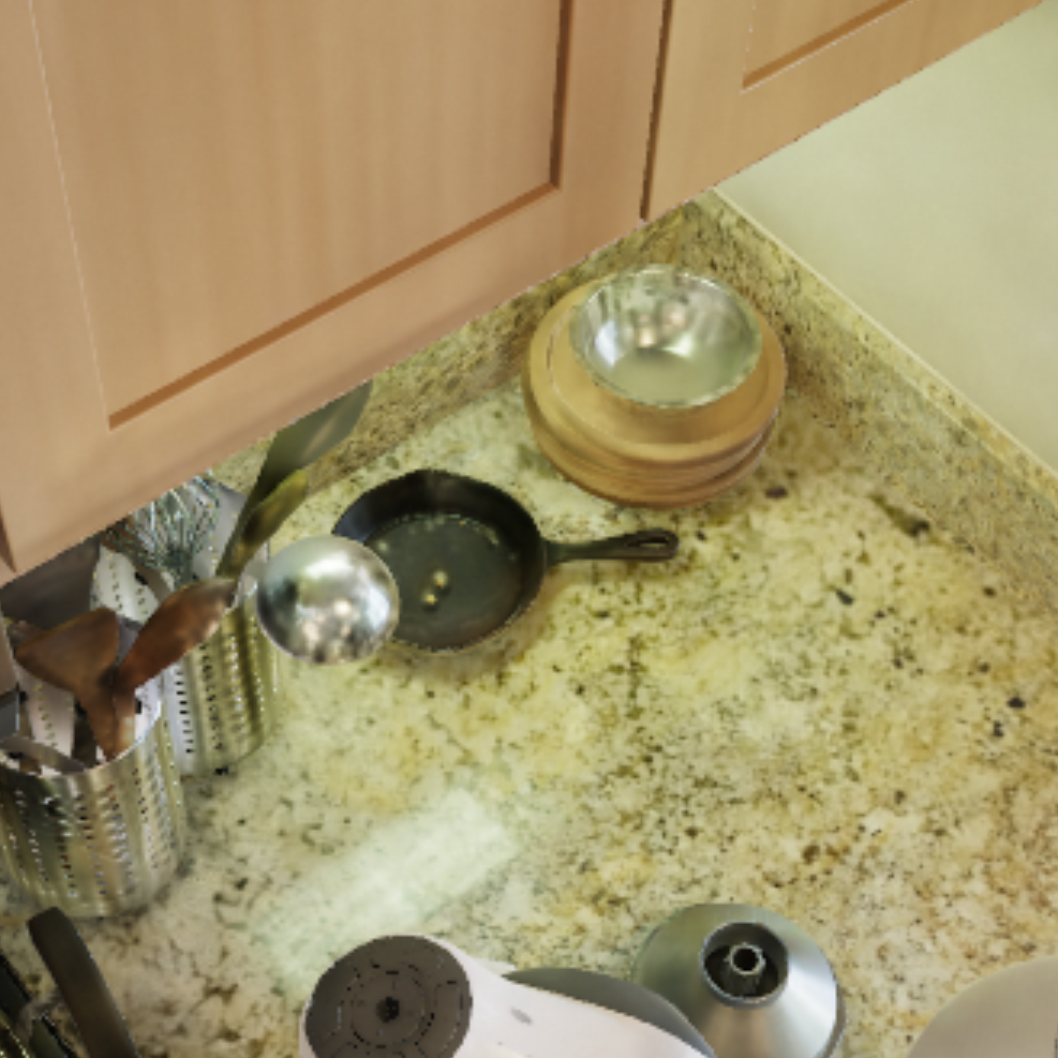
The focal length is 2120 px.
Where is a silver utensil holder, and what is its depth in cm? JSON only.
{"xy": [159, 840], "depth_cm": 134.5}
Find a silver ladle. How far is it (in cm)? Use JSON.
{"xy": [342, 612], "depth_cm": 124.3}
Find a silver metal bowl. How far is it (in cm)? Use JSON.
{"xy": [699, 336], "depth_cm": 158.1}
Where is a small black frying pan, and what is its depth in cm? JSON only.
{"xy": [487, 535], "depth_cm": 157.1}
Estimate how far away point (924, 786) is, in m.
1.463
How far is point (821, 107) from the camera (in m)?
1.097
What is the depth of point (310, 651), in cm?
125.1
